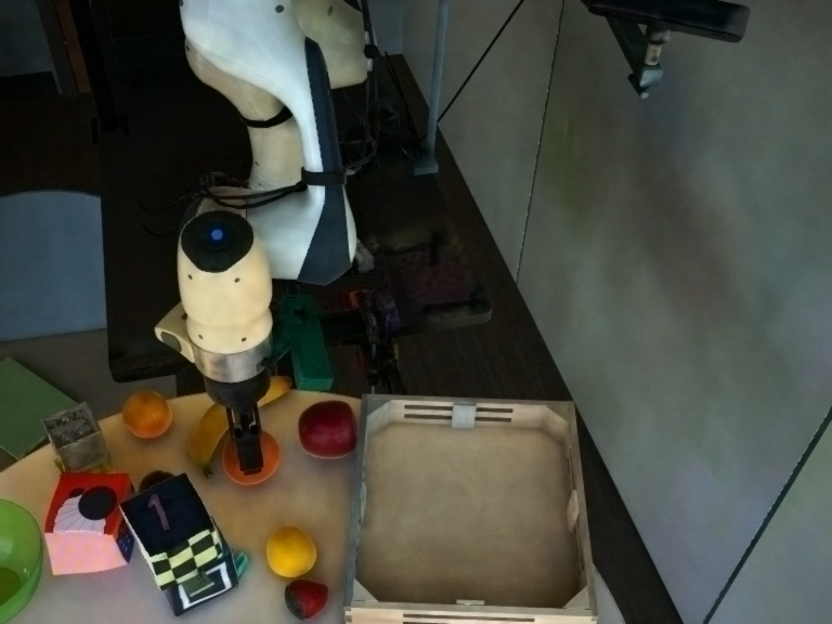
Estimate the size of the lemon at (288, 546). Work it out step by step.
Actual size ≈ 5.8 cm
Endpoints: (282, 527), (298, 576)
Size in the image = √((298 - 282)² + (576 - 527)²) = 52 px
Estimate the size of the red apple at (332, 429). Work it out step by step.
Actual size ≈ 7.5 cm
Endpoints: (298, 429), (357, 429)
Size in the image = 357 - 298 = 59 px
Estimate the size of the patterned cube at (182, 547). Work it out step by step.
Actual size ≈ 12.5 cm
Endpoints: (152, 486), (203, 589)
Size in the image = √((203 - 152)² + (589 - 486)²) = 115 px
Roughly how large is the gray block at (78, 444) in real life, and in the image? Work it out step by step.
Actual size ≈ 7.8 cm
Endpoints: (64, 409), (89, 468)
Size in the image = √((89 - 64)² + (468 - 409)²) = 64 px
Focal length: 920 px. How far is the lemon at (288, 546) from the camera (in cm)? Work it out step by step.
Depth = focal length × actual size / size in the image = 920 × 5.8 / 52 = 102.6 cm
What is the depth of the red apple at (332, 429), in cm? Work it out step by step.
Depth = focal length × actual size / size in the image = 920 × 7.5 / 59 = 116.9 cm
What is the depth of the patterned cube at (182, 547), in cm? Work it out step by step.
Depth = focal length × actual size / size in the image = 920 × 12.5 / 115 = 100.0 cm
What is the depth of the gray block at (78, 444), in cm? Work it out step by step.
Depth = focal length × actual size / size in the image = 920 × 7.8 / 64 = 112.1 cm
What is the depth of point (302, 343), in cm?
103.4
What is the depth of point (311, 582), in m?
1.052
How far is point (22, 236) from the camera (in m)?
2.010
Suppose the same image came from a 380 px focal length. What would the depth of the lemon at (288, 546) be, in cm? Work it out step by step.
Depth = focal length × actual size / size in the image = 380 × 5.8 / 52 = 42.4 cm
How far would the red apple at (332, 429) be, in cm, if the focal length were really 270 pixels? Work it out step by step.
Depth = focal length × actual size / size in the image = 270 × 7.5 / 59 = 34.3 cm
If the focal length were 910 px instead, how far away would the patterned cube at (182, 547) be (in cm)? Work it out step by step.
Depth = focal length × actual size / size in the image = 910 × 12.5 / 115 = 98.9 cm
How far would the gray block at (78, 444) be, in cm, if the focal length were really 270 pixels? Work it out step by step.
Depth = focal length × actual size / size in the image = 270 × 7.8 / 64 = 32.9 cm
